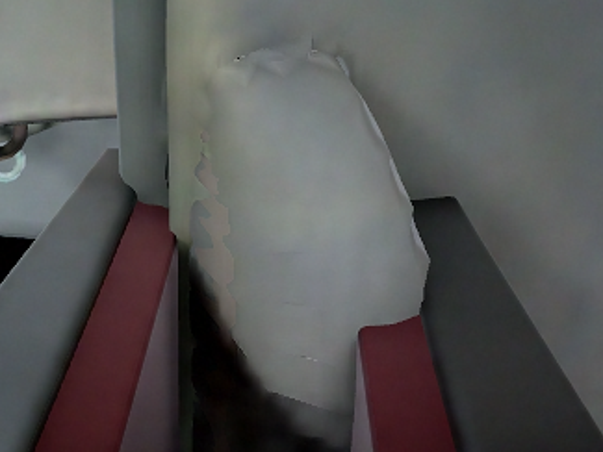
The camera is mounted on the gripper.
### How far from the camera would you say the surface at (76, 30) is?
about 20.8 centimetres

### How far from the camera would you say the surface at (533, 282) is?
about 7.0 centimetres

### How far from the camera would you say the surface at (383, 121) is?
about 6.2 centimetres

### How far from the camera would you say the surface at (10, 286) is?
about 5.0 centimetres

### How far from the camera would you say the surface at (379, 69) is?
about 6.1 centimetres

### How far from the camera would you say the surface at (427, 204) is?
about 6.3 centimetres

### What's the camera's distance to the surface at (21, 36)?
about 20.8 centimetres

